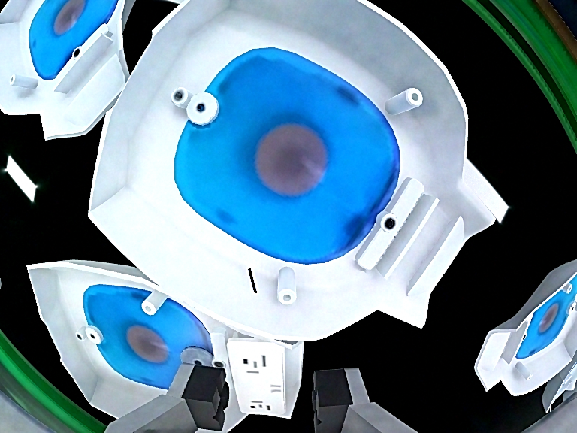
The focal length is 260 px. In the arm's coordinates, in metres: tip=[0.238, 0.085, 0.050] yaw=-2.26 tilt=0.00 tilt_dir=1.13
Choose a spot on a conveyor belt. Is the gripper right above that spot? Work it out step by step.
Conveyor belt: pixel (483, 11)
Where the gripper would land: (270, 367)
Gap right in the image ≈ 0.092 m
Gap up in the image ≈ 0.145 m
Image right, in the arm's axes = (cos(yaw), sin(yaw)) = (cos(-2.26), sin(-2.26)) = (-0.636, -0.772)
Image up, in the arm's axes = (-sin(yaw), cos(yaw)) = (0.772, -0.636)
Move = gap right × image right + gap up × image up = 0.092 × (-0.636, -0.772) + 0.145 × (0.772, -0.636) = (0.053, -0.163) m
Goal = tip + move = (0.238, 0.085) + (0.053, -0.163) = (0.291, -0.078) m
Length of the move = √(0.053² + (-0.163)²) = 0.171 m
Lined up (within 0.02 m)? 0.171 ≥ 0.02, so no
